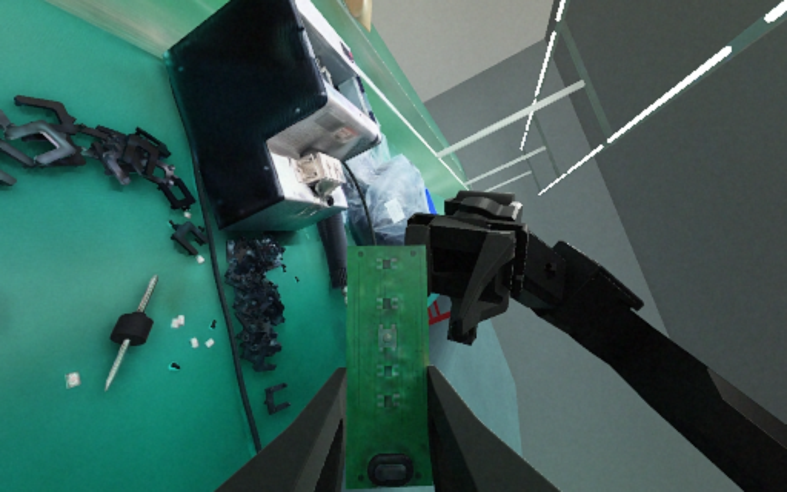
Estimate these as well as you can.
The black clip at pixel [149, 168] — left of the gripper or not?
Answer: Yes
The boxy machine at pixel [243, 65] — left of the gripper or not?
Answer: Yes
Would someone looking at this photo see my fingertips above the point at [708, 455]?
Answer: Yes.
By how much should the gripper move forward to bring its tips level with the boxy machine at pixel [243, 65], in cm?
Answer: I'd say 23.9 centimeters.
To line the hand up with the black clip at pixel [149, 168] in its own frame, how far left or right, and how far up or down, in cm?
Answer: The gripper should go 17.6 centimeters left and 4.4 centimeters up.
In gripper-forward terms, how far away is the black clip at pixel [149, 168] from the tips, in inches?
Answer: Estimated 6.5 inches.
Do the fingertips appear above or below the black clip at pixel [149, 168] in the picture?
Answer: In the picture, the fingertips are below the black clip at pixel [149, 168].
